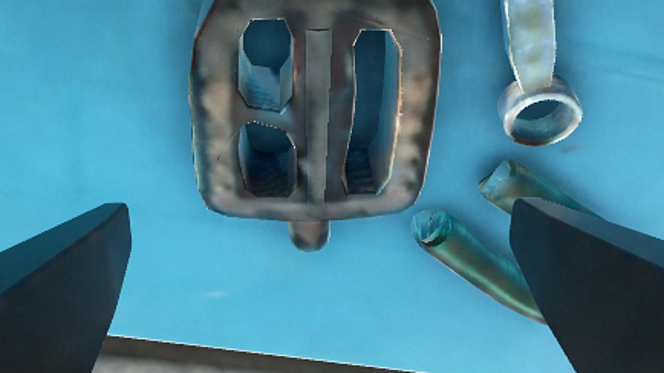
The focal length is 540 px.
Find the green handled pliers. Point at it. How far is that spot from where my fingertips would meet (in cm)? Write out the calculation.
Where the fingertips would meet: at (319, 225), depth ≈ 10.8 cm
Green handled pliers: at (441, 225), depth ≈ 18.4 cm
Forward = object depth - fingertip depth = 18.4 - 10.8 = 7.6 cm
Right of the fingertips ≈ 4.9 cm
Down from the fingertips ≈ 1.5 cm
Total distance = √(forward² + right² + down²) = √(7.6² + 4.9² + 1.5²) = 9.2 cm
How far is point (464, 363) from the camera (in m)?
0.260
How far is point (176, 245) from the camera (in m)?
0.205
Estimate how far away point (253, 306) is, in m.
0.231
